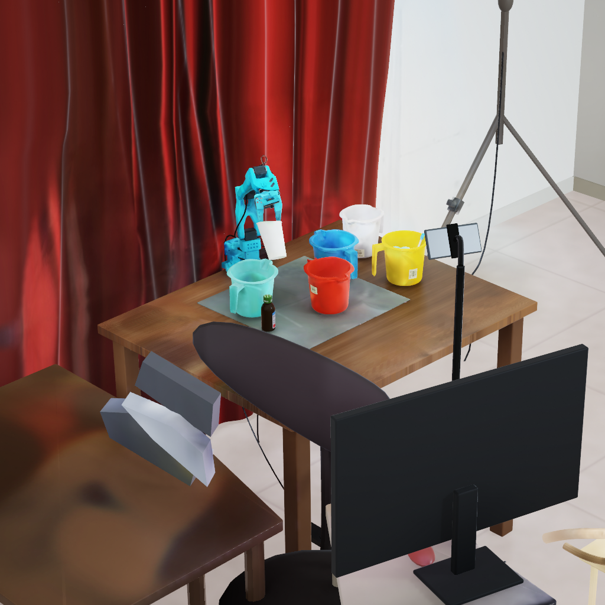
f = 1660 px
| depth to the white tapered container located at (272, 243) | 4.2 metres |
| range to the point at (39, 454) | 3.8 metres |
| d(the dark brown medicine bottle located at (266, 317), the red mug shaped bin located at (327, 288)) | 0.2 metres |
| the yellow mug shaped bin located at (400, 262) range from camera | 4.4 metres |
| the dark brown medicine bottle located at (266, 317) depth (from camera) | 4.2 metres |
| spatial distance the teal mug shaped bin located at (247, 297) to the point at (54, 89) | 0.7 metres |
| the teal mug shaped bin located at (247, 297) camera depth | 4.3 metres |
